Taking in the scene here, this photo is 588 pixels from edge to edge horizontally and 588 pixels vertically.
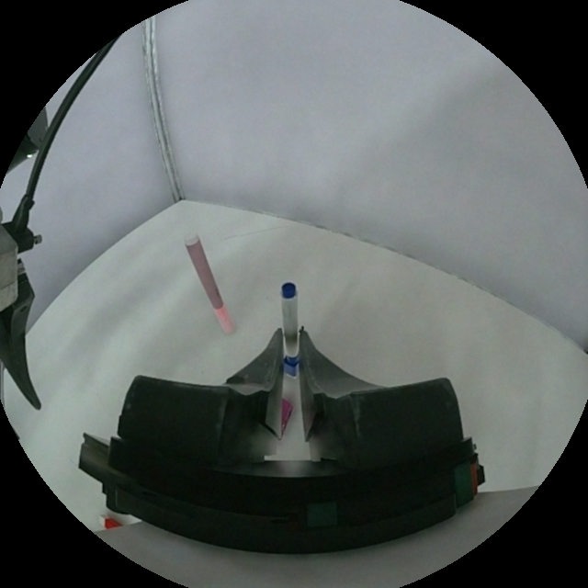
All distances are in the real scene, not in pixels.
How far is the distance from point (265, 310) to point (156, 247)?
283 mm

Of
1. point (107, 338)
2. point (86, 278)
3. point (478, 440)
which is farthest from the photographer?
point (86, 278)

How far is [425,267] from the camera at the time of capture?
11.29 inches

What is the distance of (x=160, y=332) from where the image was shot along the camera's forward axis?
0.225 meters

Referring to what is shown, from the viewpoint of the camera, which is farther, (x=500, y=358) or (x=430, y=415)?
(x=500, y=358)

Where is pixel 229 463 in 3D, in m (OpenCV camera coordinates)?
(-0.011, 0.029, 0.028)

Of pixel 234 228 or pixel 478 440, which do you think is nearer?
pixel 478 440

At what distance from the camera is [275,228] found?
367mm

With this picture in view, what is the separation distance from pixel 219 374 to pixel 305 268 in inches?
6.85

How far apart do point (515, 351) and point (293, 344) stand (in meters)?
0.309

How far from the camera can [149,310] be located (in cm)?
24.8

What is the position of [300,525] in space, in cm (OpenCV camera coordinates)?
(0.1, 2.8, 1.5)

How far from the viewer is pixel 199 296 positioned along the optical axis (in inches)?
10.33

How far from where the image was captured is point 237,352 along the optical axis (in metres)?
0.208

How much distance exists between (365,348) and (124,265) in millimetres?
435

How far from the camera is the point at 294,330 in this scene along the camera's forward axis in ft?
0.429

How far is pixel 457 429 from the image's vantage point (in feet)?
0.074

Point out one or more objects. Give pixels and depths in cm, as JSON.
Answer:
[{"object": "pink pen", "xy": [199, 263], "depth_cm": 15.2}, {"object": "white pen", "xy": [290, 329], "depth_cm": 12.9}]
